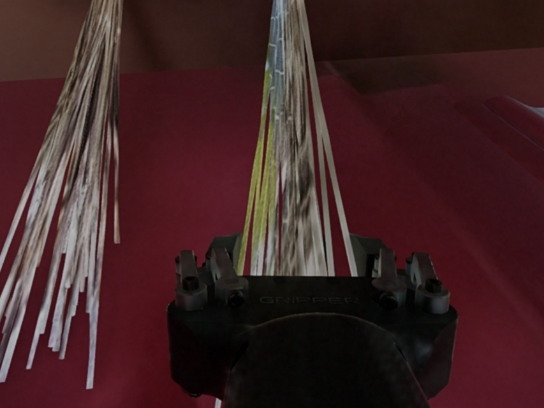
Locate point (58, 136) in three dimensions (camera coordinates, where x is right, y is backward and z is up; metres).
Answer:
(-0.181, -0.314, 0.057)

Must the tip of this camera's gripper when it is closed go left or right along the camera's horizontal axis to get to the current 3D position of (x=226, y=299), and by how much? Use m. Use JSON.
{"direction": "left", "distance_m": 0.028}

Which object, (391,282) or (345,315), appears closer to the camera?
(345,315)

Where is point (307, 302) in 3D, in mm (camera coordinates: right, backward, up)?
(12, -122, -32)

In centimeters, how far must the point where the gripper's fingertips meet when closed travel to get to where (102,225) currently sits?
14.2

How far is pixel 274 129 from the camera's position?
26.0 cm

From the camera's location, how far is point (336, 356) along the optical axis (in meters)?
0.075

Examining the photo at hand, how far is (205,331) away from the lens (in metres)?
0.108

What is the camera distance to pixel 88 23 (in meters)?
0.399

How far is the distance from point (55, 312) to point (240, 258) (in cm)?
12.5

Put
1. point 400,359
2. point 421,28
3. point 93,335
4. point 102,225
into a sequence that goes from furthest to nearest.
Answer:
point 421,28 > point 102,225 > point 93,335 > point 400,359

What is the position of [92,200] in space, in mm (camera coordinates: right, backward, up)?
(-133, -274, 3)

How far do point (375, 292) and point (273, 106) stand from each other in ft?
0.597

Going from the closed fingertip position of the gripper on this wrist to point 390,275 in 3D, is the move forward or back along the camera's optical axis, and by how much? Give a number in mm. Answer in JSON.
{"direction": "back", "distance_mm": 106}

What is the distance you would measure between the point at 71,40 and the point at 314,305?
60.1 centimetres

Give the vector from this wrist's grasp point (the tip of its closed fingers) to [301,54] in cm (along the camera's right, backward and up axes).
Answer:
(1.1, -6.8, 14.1)

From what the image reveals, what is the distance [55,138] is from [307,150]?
0.716ft

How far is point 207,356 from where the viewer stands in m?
0.105

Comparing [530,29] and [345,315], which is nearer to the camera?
[345,315]

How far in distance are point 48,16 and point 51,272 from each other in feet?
1.495

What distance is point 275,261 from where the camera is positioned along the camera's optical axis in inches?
8.21

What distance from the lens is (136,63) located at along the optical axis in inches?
23.08

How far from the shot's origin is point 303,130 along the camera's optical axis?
0.252 m

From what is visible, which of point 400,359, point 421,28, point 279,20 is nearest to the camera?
point 400,359

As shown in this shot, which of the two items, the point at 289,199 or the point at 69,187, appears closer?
the point at 289,199

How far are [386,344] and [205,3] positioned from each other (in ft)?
1.898

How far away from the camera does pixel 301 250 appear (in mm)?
215
